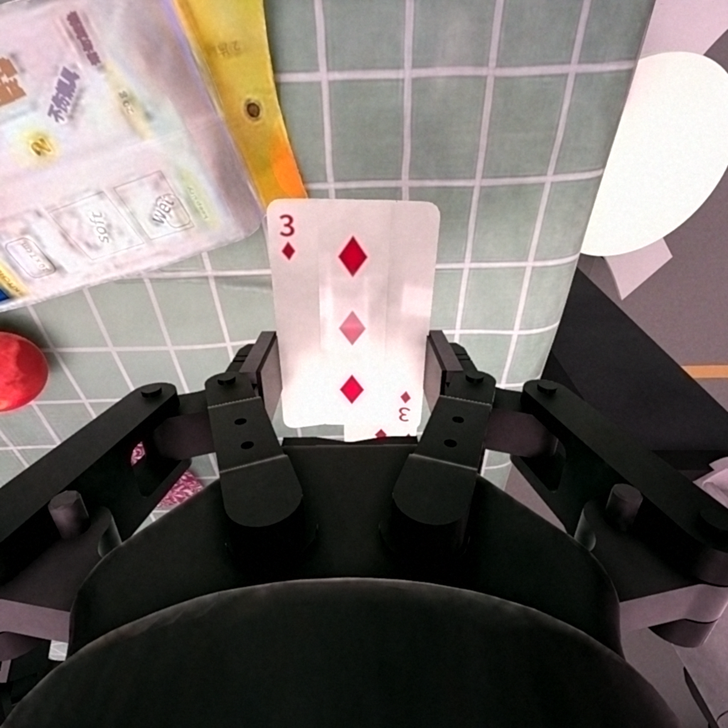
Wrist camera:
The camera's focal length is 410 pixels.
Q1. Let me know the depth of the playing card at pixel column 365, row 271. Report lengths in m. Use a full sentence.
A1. The distance between the lens and the playing card at pixel column 365, row 271 is 0.142 m.

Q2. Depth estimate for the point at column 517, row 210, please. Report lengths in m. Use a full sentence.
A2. The point at column 517, row 210 has a depth from the camera of 0.226 m.

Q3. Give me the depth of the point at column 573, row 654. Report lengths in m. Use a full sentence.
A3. Relative to the camera, the point at column 573, row 654 sits at a depth of 0.032 m.

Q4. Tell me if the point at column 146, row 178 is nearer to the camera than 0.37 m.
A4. Yes.

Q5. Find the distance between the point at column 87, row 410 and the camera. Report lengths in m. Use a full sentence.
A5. The point at column 87, row 410 appears at a camera distance of 0.311 m.

